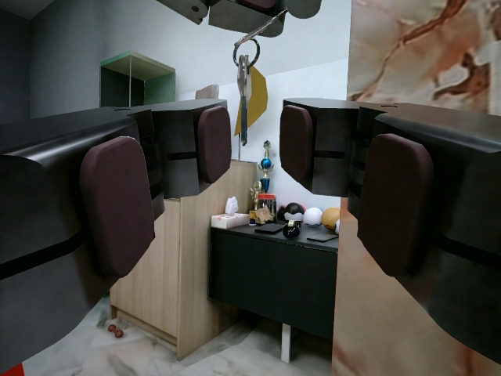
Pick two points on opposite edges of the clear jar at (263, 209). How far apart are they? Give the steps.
Physical size ≈ 10.1 cm
Edge pixels: (256, 209), (276, 209)
Size in pixels = 276 - 256 = 20 px
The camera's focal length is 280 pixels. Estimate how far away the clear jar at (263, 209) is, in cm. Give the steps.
Depth = focal length · physical size / size in pixels = 280 · 10.1 / 20 = 141.4 cm
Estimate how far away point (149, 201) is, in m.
0.074
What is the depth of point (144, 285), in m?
1.394
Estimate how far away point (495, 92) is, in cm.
29.6
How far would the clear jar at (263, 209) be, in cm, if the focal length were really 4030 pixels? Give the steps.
Depth = focal length · physical size / size in pixels = 4030 · 10.1 / 20 = 2035.2 cm
